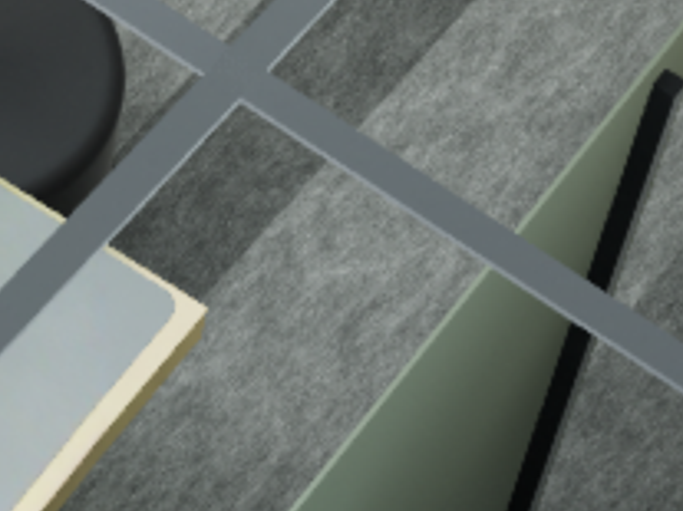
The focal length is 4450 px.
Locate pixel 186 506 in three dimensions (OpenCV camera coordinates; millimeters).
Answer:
(-184, 298, 5275)

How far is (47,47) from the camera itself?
5.354 metres

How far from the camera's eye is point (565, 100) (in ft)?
18.677

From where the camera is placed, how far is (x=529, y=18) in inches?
226.72

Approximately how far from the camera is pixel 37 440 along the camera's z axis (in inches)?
172.33

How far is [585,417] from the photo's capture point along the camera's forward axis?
542.7cm

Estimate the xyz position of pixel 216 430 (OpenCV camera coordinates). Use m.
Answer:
(-0.151, 0.210, 5.340)

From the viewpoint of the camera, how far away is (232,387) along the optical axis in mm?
5378

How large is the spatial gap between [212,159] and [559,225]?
147.1cm

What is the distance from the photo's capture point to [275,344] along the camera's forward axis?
17.785ft

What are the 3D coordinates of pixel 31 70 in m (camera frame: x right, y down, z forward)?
(-0.372, -0.221, 5.331)

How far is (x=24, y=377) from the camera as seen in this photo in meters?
4.416

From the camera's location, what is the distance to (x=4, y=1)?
211.92 inches

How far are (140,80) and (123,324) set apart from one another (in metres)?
1.183
